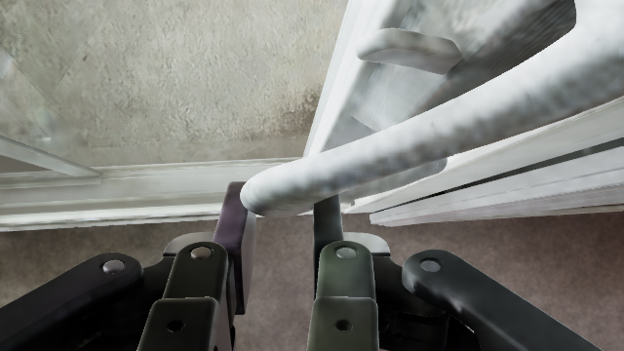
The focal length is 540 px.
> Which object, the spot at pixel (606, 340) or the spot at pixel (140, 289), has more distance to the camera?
The spot at pixel (606, 340)
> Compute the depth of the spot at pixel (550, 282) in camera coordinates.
119cm
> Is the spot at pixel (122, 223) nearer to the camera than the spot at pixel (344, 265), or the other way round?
The spot at pixel (344, 265)
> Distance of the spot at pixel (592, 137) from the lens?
32cm
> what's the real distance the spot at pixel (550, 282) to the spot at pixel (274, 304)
61cm
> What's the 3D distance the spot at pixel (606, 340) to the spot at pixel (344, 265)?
129cm
